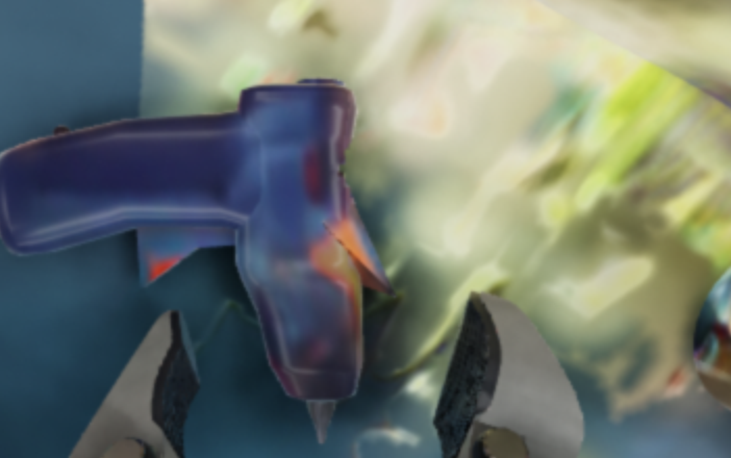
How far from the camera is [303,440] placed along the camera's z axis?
0.149m

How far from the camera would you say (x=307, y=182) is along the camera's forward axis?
4.53 inches

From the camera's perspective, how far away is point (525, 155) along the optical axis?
14.1 cm

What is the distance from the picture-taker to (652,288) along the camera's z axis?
5.88 inches

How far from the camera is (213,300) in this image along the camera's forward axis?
5.54 inches

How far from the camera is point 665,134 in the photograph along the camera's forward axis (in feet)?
0.469

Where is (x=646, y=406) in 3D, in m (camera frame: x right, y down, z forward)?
(0.103, 0.067, 0.155)

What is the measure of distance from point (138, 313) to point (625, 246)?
6.75 inches

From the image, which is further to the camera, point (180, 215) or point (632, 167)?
point (632, 167)

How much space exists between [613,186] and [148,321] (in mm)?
166

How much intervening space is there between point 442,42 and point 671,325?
0.127 meters

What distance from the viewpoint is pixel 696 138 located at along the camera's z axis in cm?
14.4

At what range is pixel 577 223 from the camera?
0.476 ft

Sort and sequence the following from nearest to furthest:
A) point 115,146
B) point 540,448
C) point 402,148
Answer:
1. point 540,448
2. point 115,146
3. point 402,148

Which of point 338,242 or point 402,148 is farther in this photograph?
point 402,148

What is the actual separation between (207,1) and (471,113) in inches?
3.56

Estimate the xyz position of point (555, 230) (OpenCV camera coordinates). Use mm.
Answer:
(64, 1, 145)
